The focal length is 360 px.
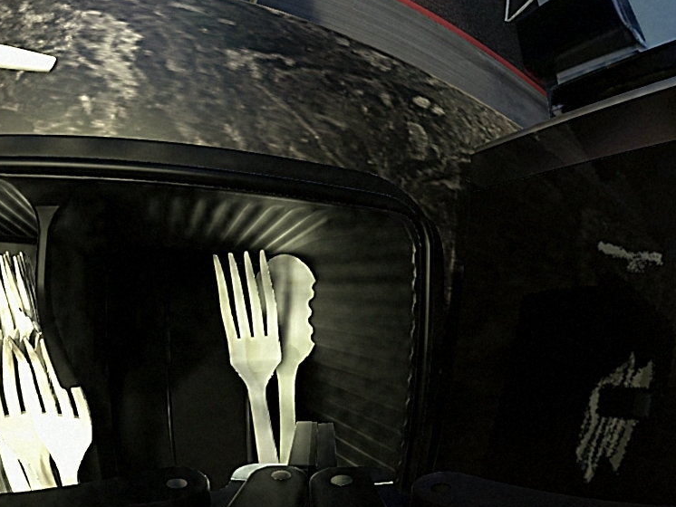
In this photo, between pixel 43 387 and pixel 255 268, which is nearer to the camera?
pixel 43 387

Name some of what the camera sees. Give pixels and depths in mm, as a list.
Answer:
- white plastic fork [15,59]: 114 mm

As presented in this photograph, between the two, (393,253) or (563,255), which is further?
(563,255)

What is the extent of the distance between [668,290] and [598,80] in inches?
9.10

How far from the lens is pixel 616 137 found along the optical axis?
12.6 centimetres

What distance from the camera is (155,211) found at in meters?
0.103

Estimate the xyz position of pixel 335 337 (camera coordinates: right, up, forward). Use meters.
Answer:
(-0.001, -0.035, 0.151)

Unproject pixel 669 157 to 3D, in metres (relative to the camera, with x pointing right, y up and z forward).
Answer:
(0.136, 0.040, 0.102)

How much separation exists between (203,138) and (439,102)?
16.4 cm

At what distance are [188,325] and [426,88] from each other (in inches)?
8.38

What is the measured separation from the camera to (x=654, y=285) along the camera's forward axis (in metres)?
0.104

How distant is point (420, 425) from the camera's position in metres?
0.115

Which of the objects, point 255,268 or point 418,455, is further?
point 255,268

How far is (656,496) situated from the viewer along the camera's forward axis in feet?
0.252

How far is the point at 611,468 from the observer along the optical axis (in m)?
0.099

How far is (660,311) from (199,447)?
209 millimetres

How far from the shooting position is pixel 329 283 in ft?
0.509

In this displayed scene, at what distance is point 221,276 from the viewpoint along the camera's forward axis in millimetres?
144
